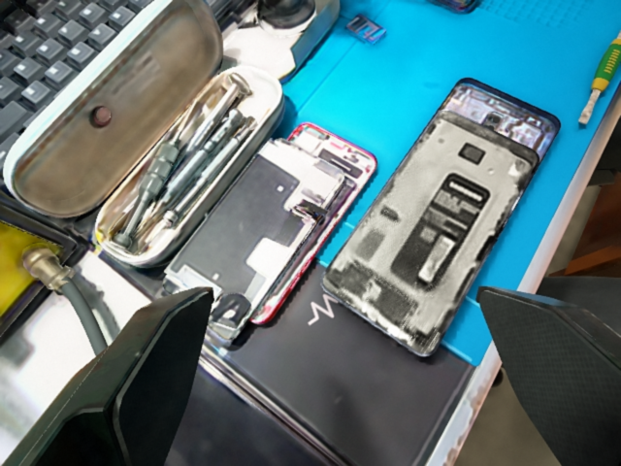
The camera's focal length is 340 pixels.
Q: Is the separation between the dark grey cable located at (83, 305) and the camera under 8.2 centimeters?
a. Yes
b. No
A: b
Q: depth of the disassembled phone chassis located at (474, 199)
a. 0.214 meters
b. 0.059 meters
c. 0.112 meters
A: a
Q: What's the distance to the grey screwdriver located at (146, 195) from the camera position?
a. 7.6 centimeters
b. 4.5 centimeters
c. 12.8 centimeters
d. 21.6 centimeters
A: d
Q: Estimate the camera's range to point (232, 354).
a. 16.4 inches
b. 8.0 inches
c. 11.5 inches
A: b
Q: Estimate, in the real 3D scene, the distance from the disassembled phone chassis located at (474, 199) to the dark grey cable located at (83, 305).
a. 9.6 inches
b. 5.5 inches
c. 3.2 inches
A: a
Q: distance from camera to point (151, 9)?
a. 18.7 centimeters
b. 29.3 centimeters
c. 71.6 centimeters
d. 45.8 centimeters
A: a
